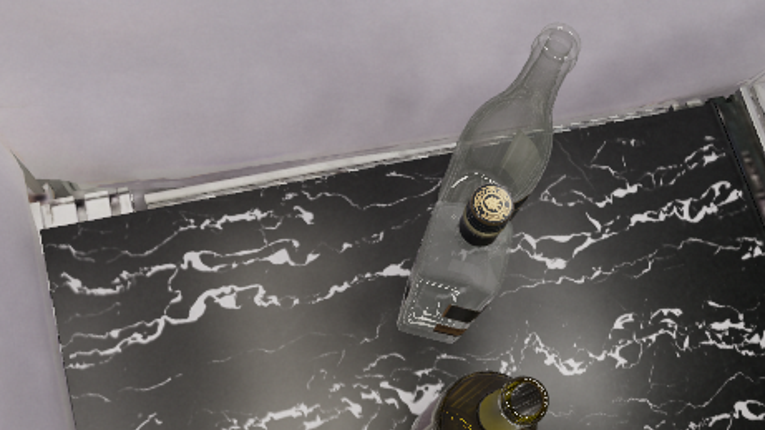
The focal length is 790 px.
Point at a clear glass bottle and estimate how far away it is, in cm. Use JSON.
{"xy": [497, 131], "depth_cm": 62.3}
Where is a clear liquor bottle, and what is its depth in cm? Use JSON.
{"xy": [452, 256], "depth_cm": 56.8}
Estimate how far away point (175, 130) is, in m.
0.689
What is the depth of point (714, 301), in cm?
83.7
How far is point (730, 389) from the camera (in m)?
0.810
